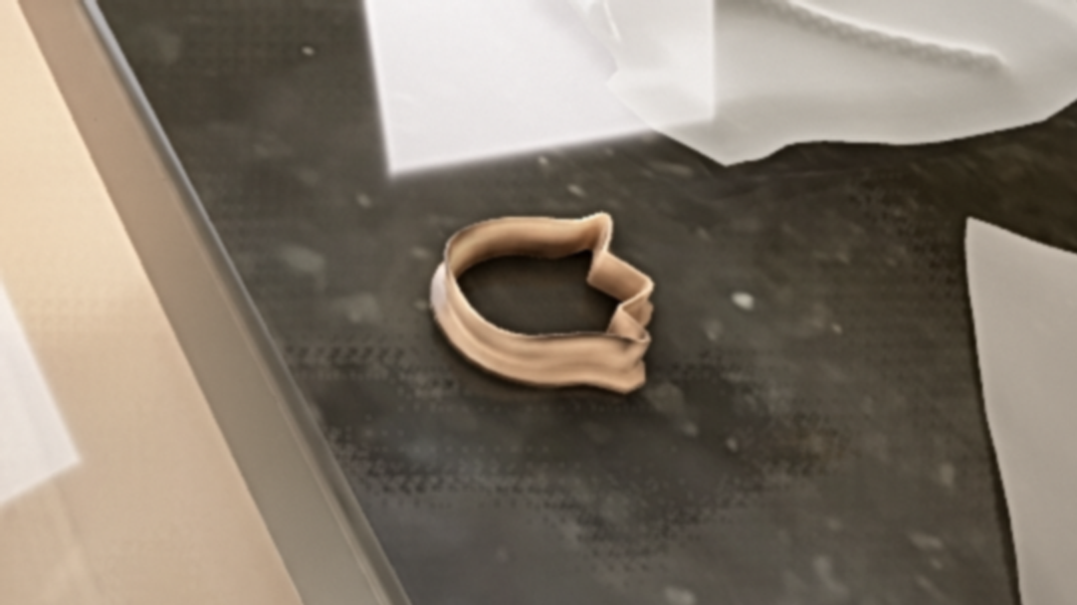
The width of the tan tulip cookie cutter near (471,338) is 54mm.
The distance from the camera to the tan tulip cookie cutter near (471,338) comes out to 210mm.
